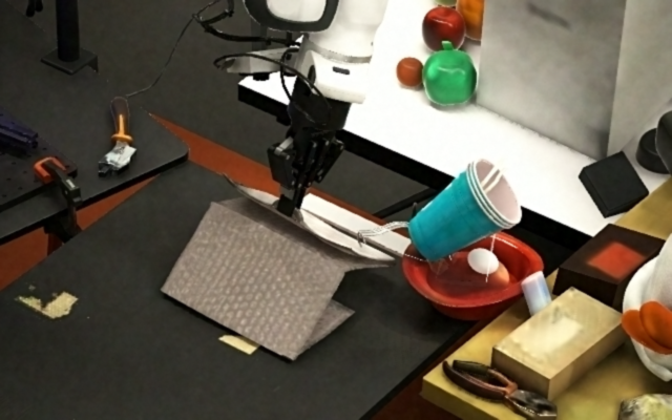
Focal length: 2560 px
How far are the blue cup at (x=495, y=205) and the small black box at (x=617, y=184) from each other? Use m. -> 0.40 m.
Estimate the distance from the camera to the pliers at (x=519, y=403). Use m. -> 3.03 m.
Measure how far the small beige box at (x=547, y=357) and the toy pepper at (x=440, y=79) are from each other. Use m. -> 0.75 m.
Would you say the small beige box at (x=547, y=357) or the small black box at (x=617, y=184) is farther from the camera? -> The small black box.
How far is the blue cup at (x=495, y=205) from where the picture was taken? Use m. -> 3.21 m.
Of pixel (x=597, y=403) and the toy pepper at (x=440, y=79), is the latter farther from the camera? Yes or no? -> Yes.
